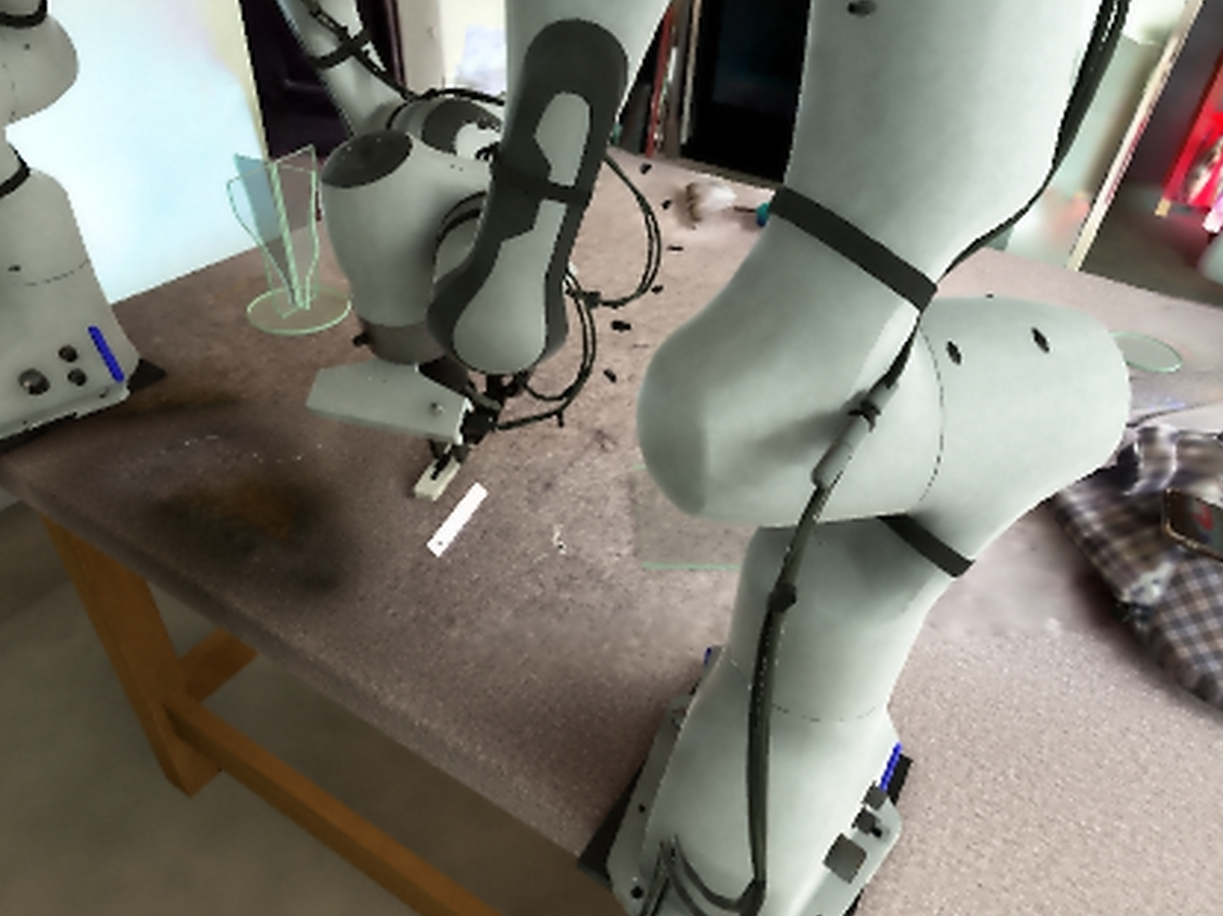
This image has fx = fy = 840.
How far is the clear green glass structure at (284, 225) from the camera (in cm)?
104.0
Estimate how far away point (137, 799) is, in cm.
139.5
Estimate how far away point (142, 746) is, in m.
1.471
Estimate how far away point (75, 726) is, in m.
1.494
